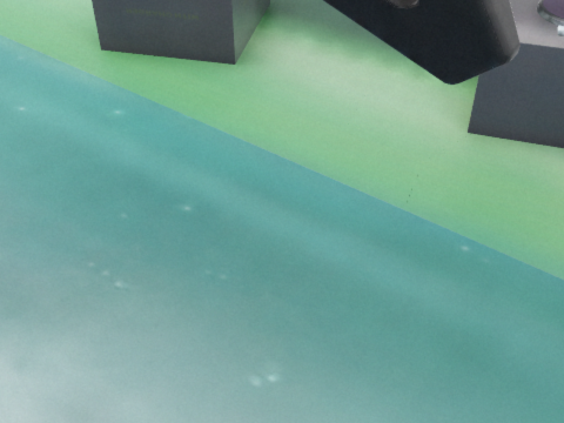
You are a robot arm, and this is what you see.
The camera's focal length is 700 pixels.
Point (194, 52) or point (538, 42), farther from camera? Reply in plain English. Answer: Point (194, 52) lies farther out.
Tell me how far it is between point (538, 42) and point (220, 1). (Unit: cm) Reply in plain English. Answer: ~18.9 centimeters
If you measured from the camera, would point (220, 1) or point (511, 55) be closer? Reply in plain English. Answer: Point (511, 55).
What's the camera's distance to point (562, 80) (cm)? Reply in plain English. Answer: Maybe 35.9 centimeters.
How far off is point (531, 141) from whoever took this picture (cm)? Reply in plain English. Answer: That's 38.7 centimeters.
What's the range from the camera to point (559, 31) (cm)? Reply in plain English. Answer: It's roughly 36.1 centimeters from the lens.
